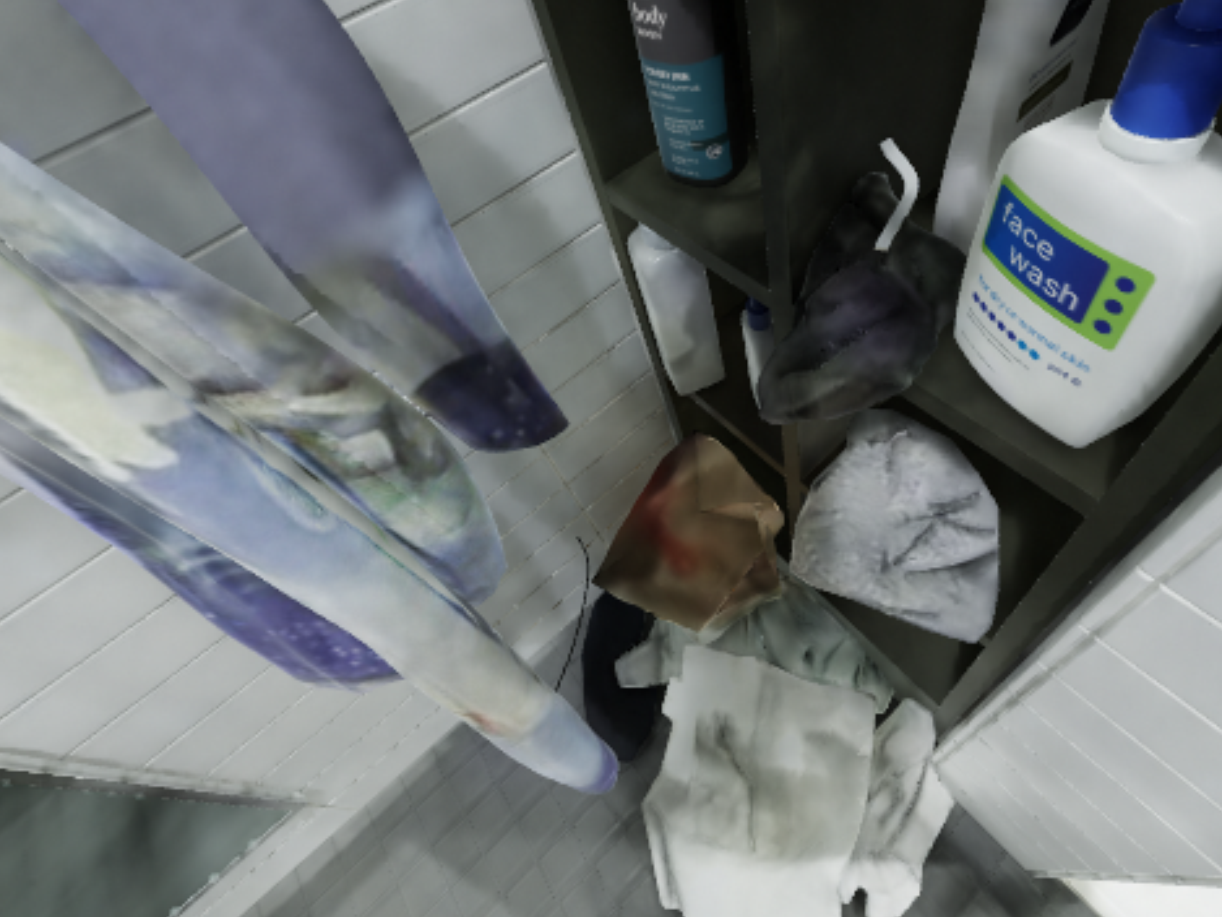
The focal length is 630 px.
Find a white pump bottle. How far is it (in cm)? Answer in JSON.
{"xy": [1176, 233], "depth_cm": 21.1}
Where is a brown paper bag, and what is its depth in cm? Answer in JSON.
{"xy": [673, 564], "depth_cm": 65.3}
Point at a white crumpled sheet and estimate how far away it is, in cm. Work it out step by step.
Pixel: (746, 879)
Endpoints: (641, 802), (857, 838)
Span in pixels = sqrt((857 - 641)^2 + (838 - 802)^2) = 219 px
Real span ≈ 24.7 cm
Depth = focal length * real span / span in pixels = 630 * 24.7 / 219 = 71.1 cm
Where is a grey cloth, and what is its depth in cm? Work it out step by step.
Pixel: (897, 543)
Endpoints: (878, 611), (946, 438)
Span in pixels = sqrt((946 - 878)^2 + (611 - 438)^2) = 186 px
Real span ≈ 14.8 cm
Depth = focal length * real span / span in pixels = 630 * 14.8 / 186 = 50.1 cm
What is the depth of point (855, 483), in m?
0.513
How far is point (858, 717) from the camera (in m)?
0.725
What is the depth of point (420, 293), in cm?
37.9
